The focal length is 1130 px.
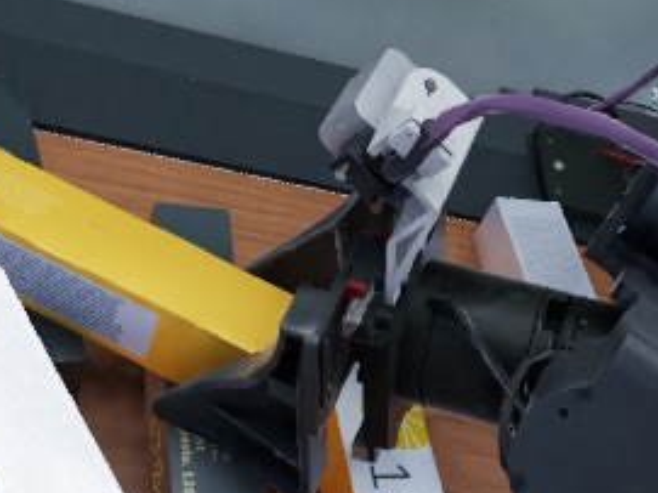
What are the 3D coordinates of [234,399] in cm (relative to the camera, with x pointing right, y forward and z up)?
(-3.8, 46.1, -6.1)

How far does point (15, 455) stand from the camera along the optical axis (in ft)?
1.435

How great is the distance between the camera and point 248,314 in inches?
19.01

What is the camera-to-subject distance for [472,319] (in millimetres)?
425

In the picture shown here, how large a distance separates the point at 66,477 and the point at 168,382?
7.5 cm

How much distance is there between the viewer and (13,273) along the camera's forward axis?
491 millimetres

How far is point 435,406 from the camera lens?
44.2 cm

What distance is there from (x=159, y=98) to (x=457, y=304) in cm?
31.1

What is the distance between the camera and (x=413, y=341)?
0.429m

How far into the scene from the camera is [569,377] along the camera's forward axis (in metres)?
0.357

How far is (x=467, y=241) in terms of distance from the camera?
686 millimetres

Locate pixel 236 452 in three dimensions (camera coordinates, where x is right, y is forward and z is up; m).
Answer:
(-0.038, 0.475, -0.085)

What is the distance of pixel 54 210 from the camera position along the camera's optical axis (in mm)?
487

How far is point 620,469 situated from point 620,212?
101mm

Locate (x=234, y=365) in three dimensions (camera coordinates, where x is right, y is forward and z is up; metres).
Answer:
(-0.037, 0.449, -0.046)
